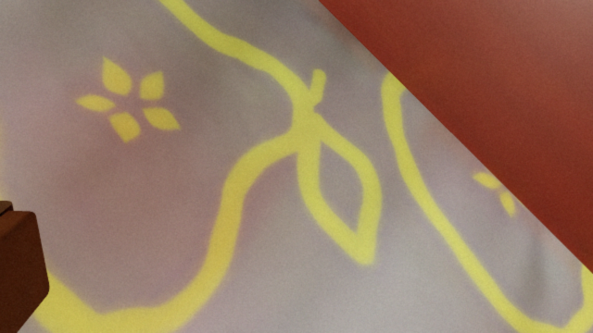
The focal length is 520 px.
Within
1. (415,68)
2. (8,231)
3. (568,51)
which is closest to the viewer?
(8,231)

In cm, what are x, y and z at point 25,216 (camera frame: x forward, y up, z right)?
(6.2, -0.6, -3.3)

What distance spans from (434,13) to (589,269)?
0.187 meters

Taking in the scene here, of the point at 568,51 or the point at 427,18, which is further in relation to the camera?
the point at 427,18

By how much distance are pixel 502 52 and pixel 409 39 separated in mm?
54

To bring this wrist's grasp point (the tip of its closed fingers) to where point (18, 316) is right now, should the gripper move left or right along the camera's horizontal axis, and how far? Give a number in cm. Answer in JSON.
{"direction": "left", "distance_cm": 3.6}

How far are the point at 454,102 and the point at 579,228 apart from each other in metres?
0.107

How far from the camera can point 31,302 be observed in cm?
6.4

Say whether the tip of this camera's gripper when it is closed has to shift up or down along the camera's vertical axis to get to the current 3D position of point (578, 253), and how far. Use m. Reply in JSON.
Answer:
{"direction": "down", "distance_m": 0.043}

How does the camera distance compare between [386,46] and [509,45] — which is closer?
[509,45]

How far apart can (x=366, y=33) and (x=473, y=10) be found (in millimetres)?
69

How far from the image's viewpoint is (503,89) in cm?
28.9

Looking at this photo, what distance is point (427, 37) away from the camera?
0.299 m

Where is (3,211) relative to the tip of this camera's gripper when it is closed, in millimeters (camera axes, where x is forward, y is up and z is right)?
(-3, 6, -39)

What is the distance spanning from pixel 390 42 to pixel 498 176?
0.108 meters

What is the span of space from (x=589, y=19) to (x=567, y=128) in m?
0.061

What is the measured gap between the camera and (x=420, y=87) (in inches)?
12.63

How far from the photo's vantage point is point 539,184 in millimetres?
310

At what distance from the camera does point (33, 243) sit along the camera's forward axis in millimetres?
64

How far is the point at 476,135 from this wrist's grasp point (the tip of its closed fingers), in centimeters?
27.4

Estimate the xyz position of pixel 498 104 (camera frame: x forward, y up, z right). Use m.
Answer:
(0.296, 0.036, 0.116)

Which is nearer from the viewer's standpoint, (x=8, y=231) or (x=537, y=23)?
(x=8, y=231)

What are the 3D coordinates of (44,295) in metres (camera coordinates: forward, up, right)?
(0.067, -0.017, -0.033)

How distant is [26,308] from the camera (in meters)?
0.063

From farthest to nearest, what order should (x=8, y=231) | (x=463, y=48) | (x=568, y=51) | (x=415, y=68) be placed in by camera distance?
1. (x=415, y=68)
2. (x=463, y=48)
3. (x=568, y=51)
4. (x=8, y=231)

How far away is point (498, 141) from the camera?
0.310m

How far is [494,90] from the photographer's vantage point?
293 mm
